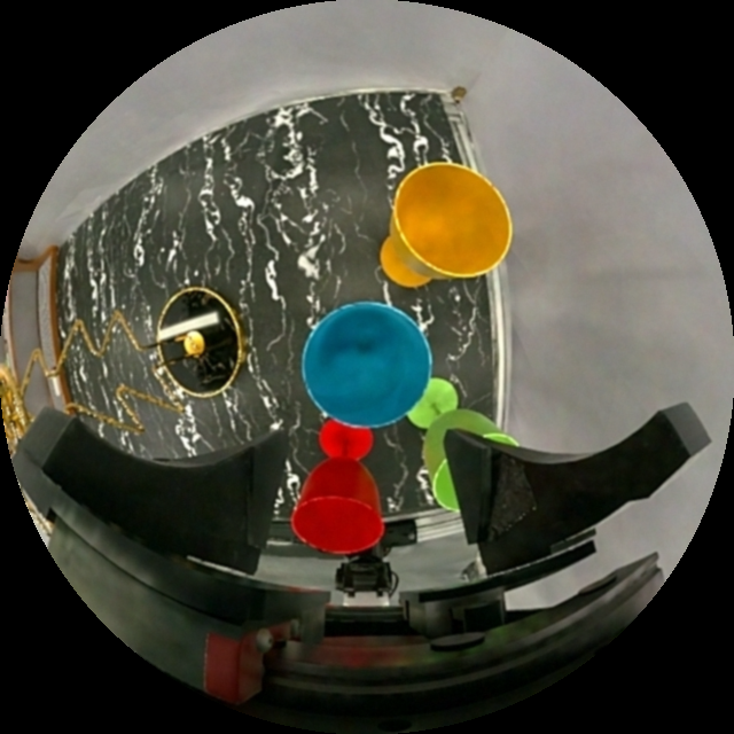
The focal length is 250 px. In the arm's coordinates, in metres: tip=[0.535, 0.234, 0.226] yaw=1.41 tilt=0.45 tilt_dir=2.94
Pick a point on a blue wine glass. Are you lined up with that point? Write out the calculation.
Blue wine glass: pixel (375, 352)
Spot straight below the gripper: (365, 365)
Gap right in the image ~ 0.010 m
Gap up in the image ~ 0.012 m
Image right, in the arm's axes = (cos(yaw), sin(yaw)) = (cos(1.41), sin(1.41)) = (0.160, 0.987)
Image up, in the arm's axes = (-sin(yaw), cos(yaw)) = (-0.987, 0.160)
Move = gap right * image right + gap up * image up = 0.010 * (0.160, 0.987) + 0.012 * (-0.987, 0.160) = (-0.010, 0.012) m
Target = tip + move = (0.535, 0.234) + (-0.010, 0.012) = (0.525, 0.246) m
Length of the move = sqrt((-0.010)**2 + 0.012**2) = 0.016 m
Lined up (within 0.02 m)? 0.016 < 0.02, so yes
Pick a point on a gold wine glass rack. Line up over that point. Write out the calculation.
Gold wine glass rack: pixel (200, 319)
Spot straight below the gripper: (365, 365)
Gap right in the image ~ -0.224 m
Gap up in the image ~ 0.052 m
Image right, in the arm's axes = (cos(yaw), sin(yaw)) = (cos(1.41), sin(1.41)) = (0.160, 0.987)
Image up, in the arm's axes = (-sin(yaw), cos(yaw)) = (-0.987, 0.160)
Move = gap right * image right + gap up * image up = -0.224 * (0.160, 0.987) + 0.052 * (-0.987, 0.160) = (-0.087, -0.213) m
Target = tip + move = (0.535, 0.234) + (-0.087, -0.213) = (0.448, 0.021) m
Length of the move = sqrt((-0.087)**2 + (-0.213)**2) = 0.230 m
Lined up before moving (within 0.02 m)? 0.230 >= 0.02, so no
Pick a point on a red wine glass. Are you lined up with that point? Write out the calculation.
Red wine glass: pixel (350, 512)
Spot straight below the gripper: (365, 365)
Gap right in the image ~ -0.018 m
Gap up in the image ~ -0.164 m
Image right, in the arm's axes = (cos(yaw), sin(yaw)) = (cos(1.41), sin(1.41)) = (0.160, 0.987)
Image up, in the arm's axes = (-sin(yaw), cos(yaw)) = (-0.987, 0.160)
Move = gap right * image right + gap up * image up = -0.018 * (0.160, 0.987) + (-0.164) * (-0.987, 0.160) = (0.159, -0.044) m
Target = tip + move = (0.535, 0.234) + (0.159, -0.044) = (0.694, 0.190) m
Length of the move = sqrt(0.159**2 + (-0.044)**2) = 0.165 m
Lined up (within 0.02 m)? 0.165 >= 0.02, so no
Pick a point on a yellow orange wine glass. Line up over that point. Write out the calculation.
Yellow orange wine glass: pixel (443, 220)
Spot straight below the gripper: (365, 365)
Gap right in the image ~ 0.073 m
Gap up in the image ~ 0.145 m
Image right, in the arm's axes = (cos(yaw), sin(yaw)) = (cos(1.41), sin(1.41)) = (0.160, 0.987)
Image up, in the arm's axes = (-sin(yaw), cos(yaw)) = (-0.987, 0.160)
Move = gap right * image right + gap up * image up = 0.073 * (0.160, 0.987) + 0.145 * (-0.987, 0.160) = (-0.131, 0.095) m
Target = tip + move = (0.535, 0.234) + (-0.131, 0.095) = (0.404, 0.329) m
Length of the move = sqrt((-0.131)**2 + 0.095**2) = 0.162 m
Lined up before moving (within 0.02 m)? 0.162 >= 0.02, so no
